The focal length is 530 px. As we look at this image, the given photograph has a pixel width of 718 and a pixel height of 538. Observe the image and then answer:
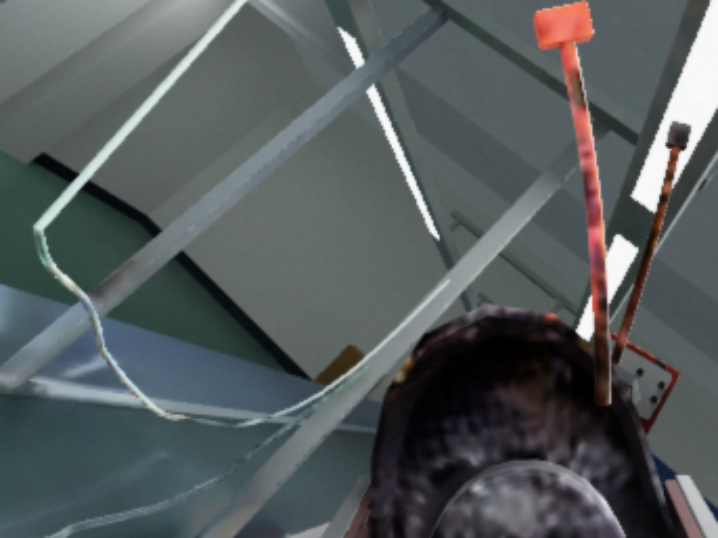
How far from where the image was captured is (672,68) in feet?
1.580

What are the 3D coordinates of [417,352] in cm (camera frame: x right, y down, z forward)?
(1.5, 1.8, 11.5)

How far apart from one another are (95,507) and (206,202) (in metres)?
0.485

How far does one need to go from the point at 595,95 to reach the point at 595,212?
91.4 cm

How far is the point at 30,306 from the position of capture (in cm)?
147.6

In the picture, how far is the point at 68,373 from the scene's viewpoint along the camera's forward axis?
1.318m

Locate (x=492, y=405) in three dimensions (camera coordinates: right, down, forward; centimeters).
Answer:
(3.5, 3.3, 12.6)

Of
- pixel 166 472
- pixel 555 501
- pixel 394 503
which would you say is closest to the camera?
pixel 555 501

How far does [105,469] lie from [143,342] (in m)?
0.766

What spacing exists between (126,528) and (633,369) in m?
0.894

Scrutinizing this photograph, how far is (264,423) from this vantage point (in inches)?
71.04

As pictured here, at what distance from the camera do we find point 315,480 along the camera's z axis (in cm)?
167.9

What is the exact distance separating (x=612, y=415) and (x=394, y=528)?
5.7 cm

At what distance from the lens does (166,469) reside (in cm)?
117.3

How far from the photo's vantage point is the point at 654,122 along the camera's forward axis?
0.572m

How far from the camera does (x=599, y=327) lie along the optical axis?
0.102 metres

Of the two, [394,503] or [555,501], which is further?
[394,503]

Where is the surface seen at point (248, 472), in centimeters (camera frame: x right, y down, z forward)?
(-20.7, 47.3, 141.3)

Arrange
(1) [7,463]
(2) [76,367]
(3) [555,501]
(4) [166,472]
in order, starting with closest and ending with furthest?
(3) [555,501] < (1) [7,463] < (4) [166,472] < (2) [76,367]

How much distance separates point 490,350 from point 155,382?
1.561 meters

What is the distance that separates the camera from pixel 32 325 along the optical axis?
140.1cm

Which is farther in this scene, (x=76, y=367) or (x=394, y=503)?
(x=76, y=367)
